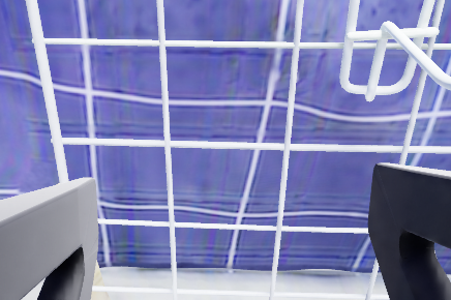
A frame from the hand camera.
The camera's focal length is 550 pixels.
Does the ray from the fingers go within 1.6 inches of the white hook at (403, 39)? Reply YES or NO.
NO
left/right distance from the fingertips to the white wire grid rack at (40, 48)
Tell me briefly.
2.6 inches to the left, roughly.
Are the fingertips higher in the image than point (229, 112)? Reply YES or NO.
NO.
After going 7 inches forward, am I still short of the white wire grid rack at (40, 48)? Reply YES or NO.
NO
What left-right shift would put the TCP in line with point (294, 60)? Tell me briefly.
Close to 1.3 inches to the right.
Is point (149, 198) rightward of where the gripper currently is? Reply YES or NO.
NO
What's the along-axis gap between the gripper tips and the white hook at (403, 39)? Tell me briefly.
3.2 inches more.
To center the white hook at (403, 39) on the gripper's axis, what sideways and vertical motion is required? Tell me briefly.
Shift 2.5 inches to the right and 0.5 inches up.
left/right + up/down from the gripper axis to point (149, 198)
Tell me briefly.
Go 1.4 inches to the left and 5.8 inches down.
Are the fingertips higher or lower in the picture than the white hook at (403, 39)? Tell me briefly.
The fingertips are lower in the picture.
